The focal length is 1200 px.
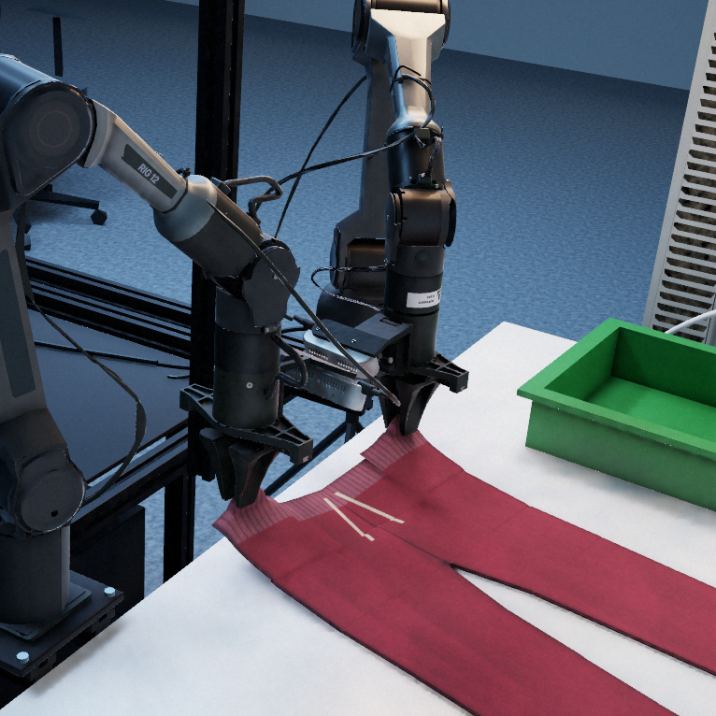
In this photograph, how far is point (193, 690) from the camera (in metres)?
0.94

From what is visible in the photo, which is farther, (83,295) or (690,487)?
(83,295)

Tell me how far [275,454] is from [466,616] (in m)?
0.22

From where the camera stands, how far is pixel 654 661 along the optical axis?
1.02 metres

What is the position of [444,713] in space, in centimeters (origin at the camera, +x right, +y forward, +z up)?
(6.8, 94.0, -27.9)

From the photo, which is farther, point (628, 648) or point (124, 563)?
point (124, 563)

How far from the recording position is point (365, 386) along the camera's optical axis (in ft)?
3.50

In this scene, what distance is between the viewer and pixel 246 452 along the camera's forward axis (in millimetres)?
1046

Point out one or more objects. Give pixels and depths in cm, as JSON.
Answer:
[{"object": "jogging trousers", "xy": [393, 507], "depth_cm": 119.9}, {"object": "tub", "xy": [593, 406], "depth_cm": 130.2}]

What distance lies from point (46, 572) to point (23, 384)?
0.16 meters

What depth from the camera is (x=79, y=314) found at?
1.61 m

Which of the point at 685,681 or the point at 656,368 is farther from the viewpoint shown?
the point at 656,368

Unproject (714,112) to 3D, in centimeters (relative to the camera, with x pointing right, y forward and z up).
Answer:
(50.4, 169.5, 34.7)

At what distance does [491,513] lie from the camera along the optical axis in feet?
3.97

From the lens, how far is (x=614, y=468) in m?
1.31

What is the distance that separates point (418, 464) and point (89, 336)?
0.54 m

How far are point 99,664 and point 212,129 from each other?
1.614 ft

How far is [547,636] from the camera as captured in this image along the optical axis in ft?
3.39
